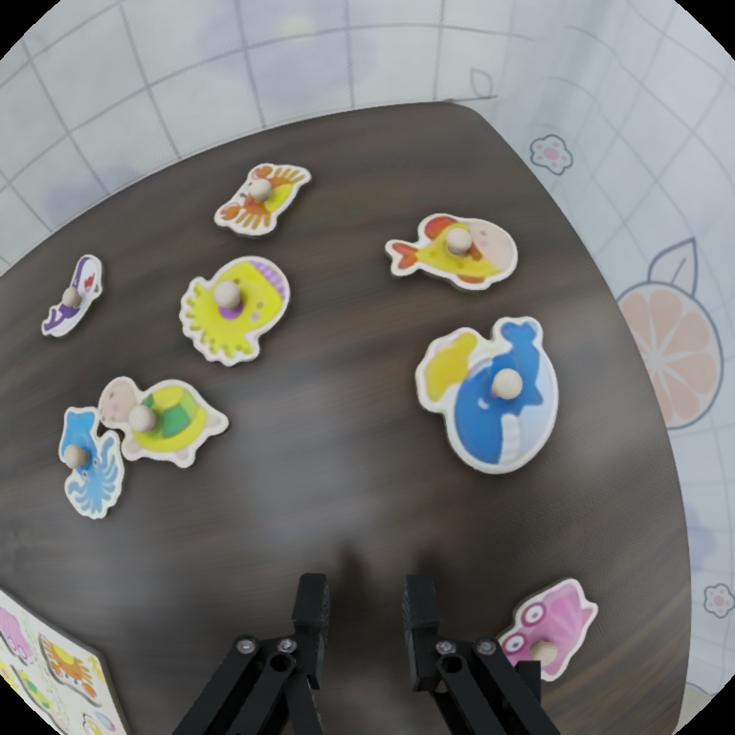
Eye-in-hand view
Is the point at (232, 67) less than 10 cm from the camera? Answer in JSON. Answer: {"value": false}
Is the point at (164, 562) less than 5 cm from the camera? Answer in JSON. Answer: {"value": false}
Is the point at (383, 695) less than 21 cm from the camera? Answer in JSON. Answer: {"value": true}
Is the point at (125, 363) less than 7 cm from the camera? Answer in JSON. Answer: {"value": false}
Is the point at (373, 377) less than 32 cm from the camera? Answer in JSON. Answer: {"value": true}
